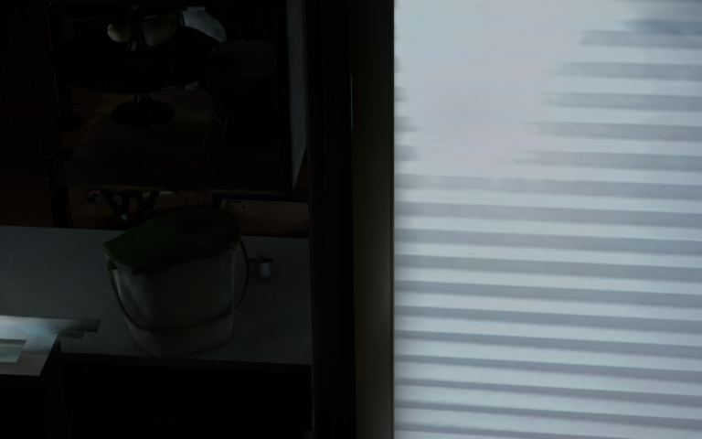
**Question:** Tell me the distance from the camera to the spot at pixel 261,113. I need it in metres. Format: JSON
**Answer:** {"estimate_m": 2.92}

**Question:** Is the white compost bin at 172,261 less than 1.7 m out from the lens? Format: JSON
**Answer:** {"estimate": false}

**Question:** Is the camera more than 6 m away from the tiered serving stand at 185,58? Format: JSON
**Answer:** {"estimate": false}

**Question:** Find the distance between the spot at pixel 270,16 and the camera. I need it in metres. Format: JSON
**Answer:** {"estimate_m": 4.26}

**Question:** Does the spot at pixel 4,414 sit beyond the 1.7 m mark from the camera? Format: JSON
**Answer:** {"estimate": true}

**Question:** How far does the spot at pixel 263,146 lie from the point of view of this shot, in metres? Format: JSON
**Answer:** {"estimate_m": 2.95}

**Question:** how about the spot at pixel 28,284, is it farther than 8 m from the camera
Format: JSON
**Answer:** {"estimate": false}

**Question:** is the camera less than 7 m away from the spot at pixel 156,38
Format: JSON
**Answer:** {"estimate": true}

